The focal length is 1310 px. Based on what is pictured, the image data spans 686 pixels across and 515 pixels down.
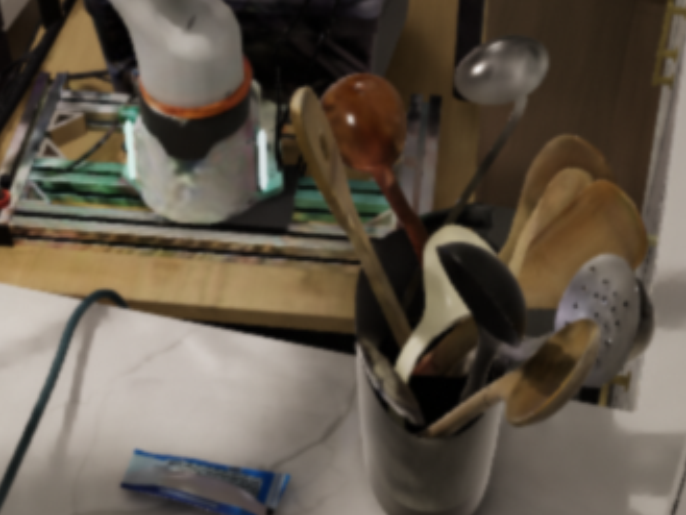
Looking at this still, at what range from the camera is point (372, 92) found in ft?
3.37

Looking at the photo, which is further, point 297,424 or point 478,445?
point 297,424

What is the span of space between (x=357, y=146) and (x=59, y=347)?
30.6 centimetres

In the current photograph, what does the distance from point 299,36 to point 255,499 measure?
68.2 cm

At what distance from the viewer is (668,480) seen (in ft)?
3.40

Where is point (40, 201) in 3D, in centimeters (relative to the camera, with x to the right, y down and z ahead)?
(-35.0, -6.5, 150.1)

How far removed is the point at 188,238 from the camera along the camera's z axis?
57.22 inches

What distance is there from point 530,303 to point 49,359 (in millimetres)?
438

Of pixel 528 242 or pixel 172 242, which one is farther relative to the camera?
pixel 172 242

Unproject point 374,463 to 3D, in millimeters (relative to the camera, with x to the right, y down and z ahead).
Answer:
(23, 154, 982)

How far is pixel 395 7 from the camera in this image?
1.64 metres

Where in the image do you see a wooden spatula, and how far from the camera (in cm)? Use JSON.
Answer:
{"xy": [313, 132], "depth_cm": 86.9}

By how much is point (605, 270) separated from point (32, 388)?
0.51 metres

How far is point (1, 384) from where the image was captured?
3.621ft

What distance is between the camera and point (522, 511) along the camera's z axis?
101.5 cm

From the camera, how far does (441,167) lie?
62.12 inches

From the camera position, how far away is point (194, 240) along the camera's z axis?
1.45 meters

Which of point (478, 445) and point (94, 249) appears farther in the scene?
point (94, 249)
